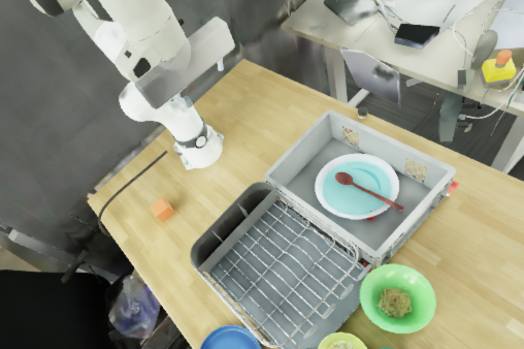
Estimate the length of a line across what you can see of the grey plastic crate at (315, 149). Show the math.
Physical size ≈ 40.7 cm
Edge pixels: (307, 129), (419, 225)
Size in the image = √((419 - 307)² + (225 - 129)²) = 148 px
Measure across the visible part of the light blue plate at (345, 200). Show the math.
Physical size ≈ 22.9 cm
Edge pixels: (314, 186), (398, 186)
Size in the image = 398 - 314 = 84 px
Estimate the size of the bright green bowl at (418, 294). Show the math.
Physical size ≈ 15.6 cm
Edge pixels: (397, 264), (397, 333)
Size in the image = 333 - 264 = 69 px
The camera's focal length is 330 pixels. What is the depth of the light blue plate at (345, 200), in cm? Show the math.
Distance from the camera = focal length × physical size / size in the image = 330 × 22.9 / 84 = 90.0 cm
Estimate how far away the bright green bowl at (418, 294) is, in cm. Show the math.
Distance from the camera = focal length × physical size / size in the image = 330 × 15.6 / 69 = 74.6 cm
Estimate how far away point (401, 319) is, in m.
0.782
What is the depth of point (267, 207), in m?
0.961
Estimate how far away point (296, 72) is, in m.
1.853
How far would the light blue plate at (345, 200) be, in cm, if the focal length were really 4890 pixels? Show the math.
Distance from the camera = focal length × physical size / size in the image = 4890 × 22.9 / 84 = 1333.1 cm
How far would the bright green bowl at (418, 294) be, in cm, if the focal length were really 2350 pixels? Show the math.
Distance from the camera = focal length × physical size / size in the image = 2350 × 15.6 / 69 = 531.3 cm
